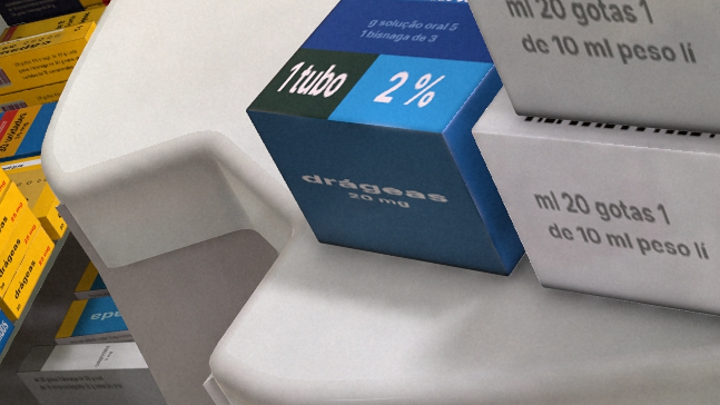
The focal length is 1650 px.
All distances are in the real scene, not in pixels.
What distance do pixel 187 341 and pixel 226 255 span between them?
0.04 meters

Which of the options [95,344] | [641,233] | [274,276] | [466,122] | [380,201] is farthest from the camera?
[95,344]

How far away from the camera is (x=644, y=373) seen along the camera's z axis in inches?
14.70

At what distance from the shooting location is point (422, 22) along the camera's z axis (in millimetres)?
423

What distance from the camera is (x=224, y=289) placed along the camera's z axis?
0.56m

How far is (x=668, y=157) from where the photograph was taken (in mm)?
343

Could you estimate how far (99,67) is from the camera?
57.9cm

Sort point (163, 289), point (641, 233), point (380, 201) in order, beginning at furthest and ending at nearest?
point (163, 289), point (380, 201), point (641, 233)

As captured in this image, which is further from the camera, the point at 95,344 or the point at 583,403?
the point at 95,344

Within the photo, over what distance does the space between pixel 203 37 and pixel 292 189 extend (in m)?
0.14

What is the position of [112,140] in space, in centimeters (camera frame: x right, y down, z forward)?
(-8.0, -2.0, 53.9)

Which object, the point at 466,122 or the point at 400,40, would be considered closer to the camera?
the point at 466,122

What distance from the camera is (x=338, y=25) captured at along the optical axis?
43.9 centimetres

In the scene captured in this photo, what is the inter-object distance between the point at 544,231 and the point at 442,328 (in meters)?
0.04

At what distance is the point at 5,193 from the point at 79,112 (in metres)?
0.66

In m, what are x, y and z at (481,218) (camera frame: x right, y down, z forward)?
(0.030, 0.004, 0.401)

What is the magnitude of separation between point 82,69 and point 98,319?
83.3 cm

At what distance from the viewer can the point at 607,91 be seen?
1.140ft

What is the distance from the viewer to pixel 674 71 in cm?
33.2

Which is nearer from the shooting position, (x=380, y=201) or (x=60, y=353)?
(x=380, y=201)

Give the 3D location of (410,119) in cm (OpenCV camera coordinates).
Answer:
(1.2, -2.0, 39.3)

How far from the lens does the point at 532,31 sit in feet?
1.14

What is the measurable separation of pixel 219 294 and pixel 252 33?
0.09 metres
